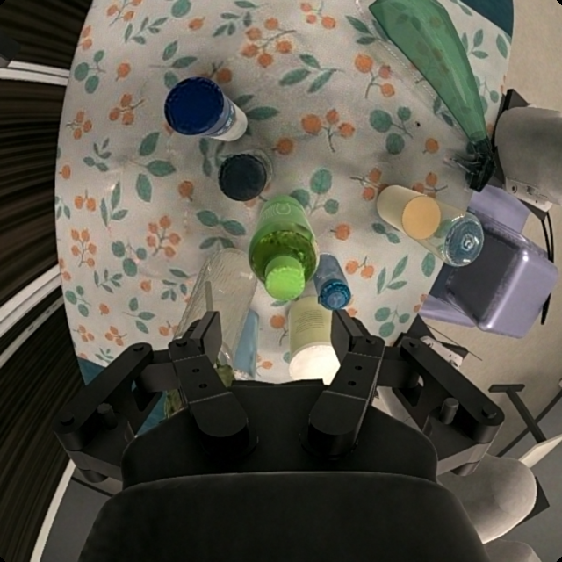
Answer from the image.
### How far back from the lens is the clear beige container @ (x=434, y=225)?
22.4 cm

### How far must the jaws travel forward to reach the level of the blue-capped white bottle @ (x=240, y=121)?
16.1 cm

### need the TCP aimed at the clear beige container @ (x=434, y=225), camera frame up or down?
up

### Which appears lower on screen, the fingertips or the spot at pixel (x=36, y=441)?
the spot at pixel (x=36, y=441)

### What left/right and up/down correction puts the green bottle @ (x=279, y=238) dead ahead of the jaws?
0.3 cm to the right; 4.2 cm up

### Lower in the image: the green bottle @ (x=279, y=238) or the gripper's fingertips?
the gripper's fingertips

